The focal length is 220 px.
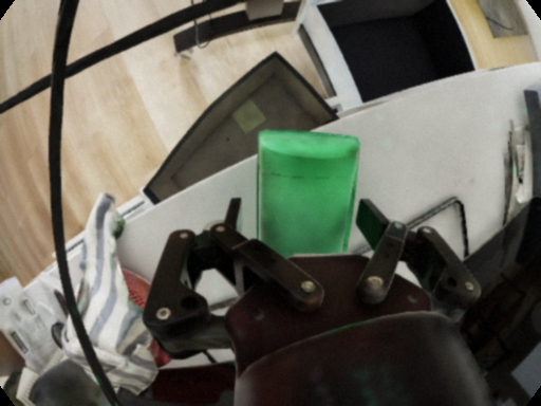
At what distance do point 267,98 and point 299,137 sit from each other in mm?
287

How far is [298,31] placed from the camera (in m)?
0.517

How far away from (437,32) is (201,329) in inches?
37.19

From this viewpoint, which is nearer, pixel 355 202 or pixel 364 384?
pixel 364 384

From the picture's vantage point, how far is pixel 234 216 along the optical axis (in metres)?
0.128

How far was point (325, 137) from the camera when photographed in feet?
0.523

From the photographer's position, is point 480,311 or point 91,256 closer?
point 480,311

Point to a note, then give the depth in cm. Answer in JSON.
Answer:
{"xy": [245, 115], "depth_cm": 40.7}

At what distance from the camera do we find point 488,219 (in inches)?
10.79

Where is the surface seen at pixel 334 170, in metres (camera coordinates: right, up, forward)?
(0.042, 0.021, 0.141)

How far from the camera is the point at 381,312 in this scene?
0.219ft

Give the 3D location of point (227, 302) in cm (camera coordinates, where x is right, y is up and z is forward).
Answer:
(-5.9, -13.7, 28.3)

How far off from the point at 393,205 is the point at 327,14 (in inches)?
20.87

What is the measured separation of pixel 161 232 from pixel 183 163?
0.211 meters

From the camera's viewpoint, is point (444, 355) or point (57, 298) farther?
point (57, 298)

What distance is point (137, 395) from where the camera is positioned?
0.843ft

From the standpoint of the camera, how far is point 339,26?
1.785ft

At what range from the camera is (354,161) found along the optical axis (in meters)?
0.146
